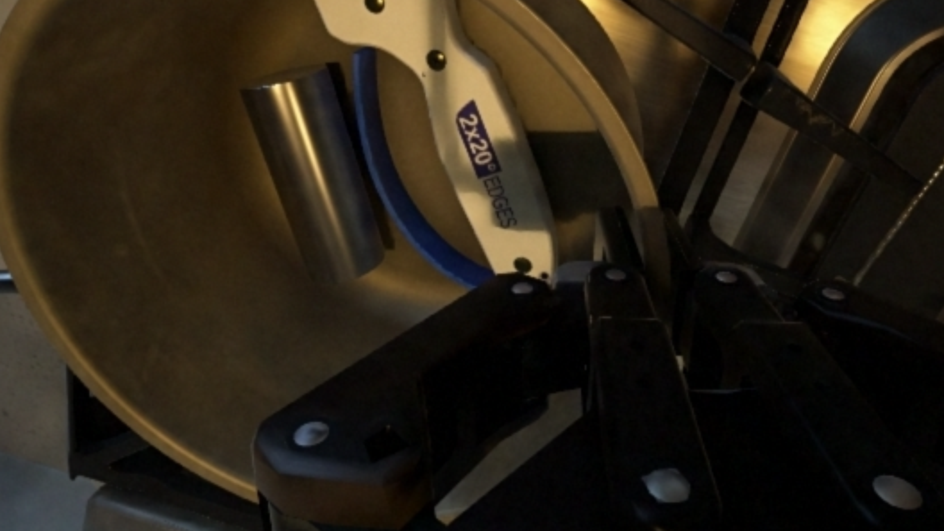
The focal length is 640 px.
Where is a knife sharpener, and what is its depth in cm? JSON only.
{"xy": [503, 174], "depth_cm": 23.1}
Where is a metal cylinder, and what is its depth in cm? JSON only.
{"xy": [294, 143], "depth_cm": 22.0}
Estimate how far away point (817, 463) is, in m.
0.076
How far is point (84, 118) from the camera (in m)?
0.175
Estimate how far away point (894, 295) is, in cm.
30.8
